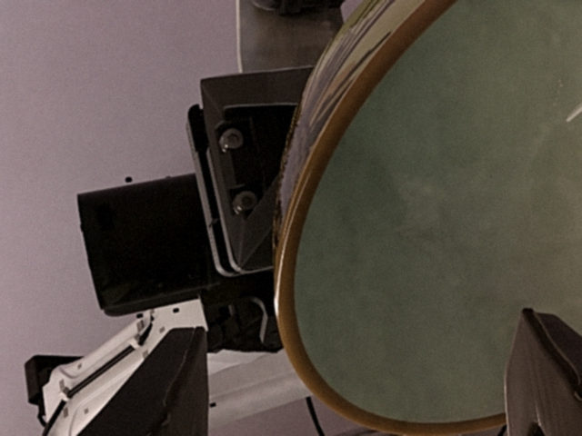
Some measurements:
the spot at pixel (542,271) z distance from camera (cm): 18
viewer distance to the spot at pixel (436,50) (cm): 16
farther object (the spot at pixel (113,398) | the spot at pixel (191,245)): spot at pixel (191,245)
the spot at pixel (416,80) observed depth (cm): 16
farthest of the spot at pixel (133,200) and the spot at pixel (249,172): spot at pixel (133,200)
